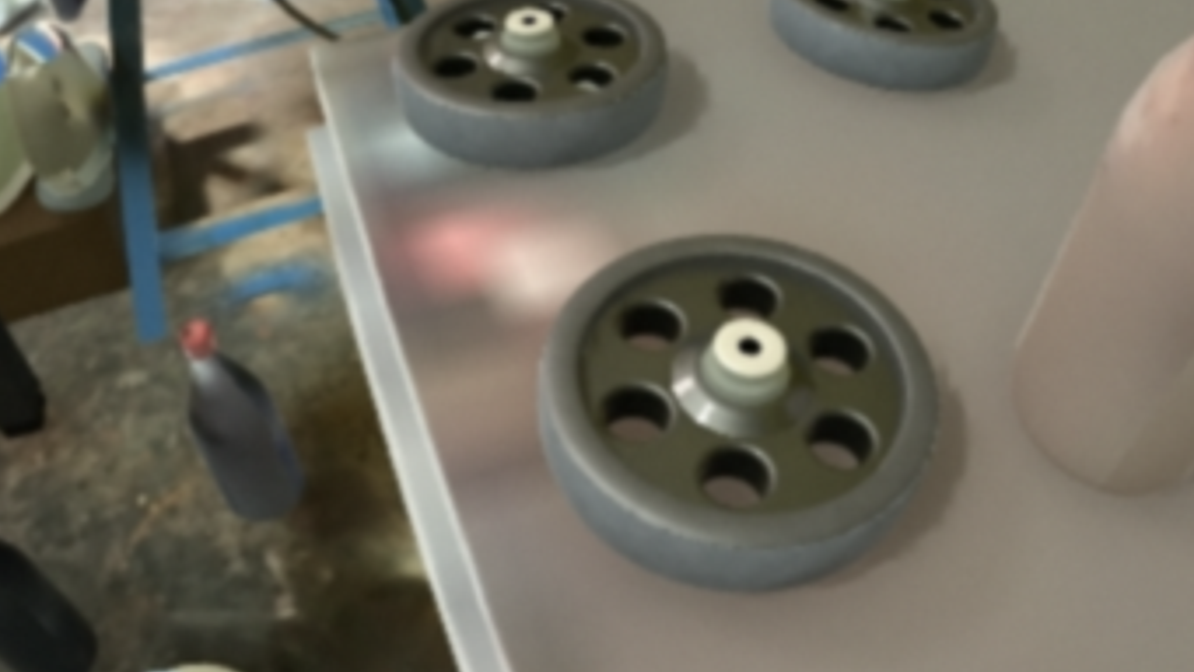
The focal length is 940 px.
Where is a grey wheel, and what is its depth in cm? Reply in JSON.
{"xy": [656, 498], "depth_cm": 10.9}
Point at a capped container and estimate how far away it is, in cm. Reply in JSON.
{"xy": [1164, 334], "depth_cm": 9.8}
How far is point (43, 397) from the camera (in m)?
0.760
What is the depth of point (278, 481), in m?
0.653
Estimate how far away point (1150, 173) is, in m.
0.093
